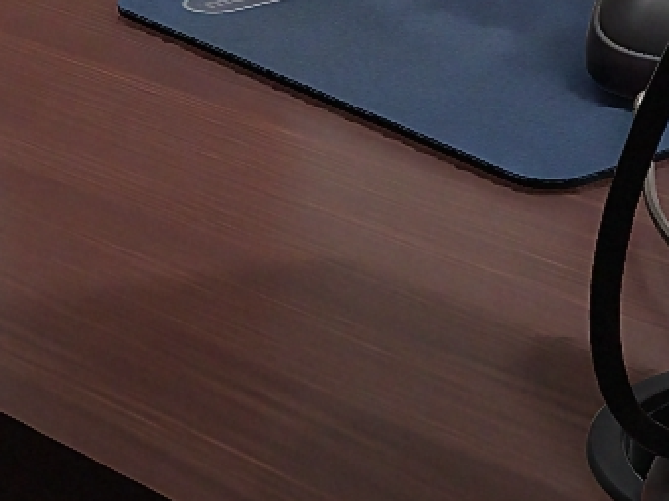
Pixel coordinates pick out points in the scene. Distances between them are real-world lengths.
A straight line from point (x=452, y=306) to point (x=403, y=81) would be 122 millimeters long.
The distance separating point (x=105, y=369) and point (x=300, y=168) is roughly 103 millimeters.
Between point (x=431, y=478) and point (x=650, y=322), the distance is 72 millimeters.
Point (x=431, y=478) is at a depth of 321 millimeters.
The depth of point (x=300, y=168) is 446 millimeters.
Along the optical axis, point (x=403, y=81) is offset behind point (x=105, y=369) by 133 millimeters.
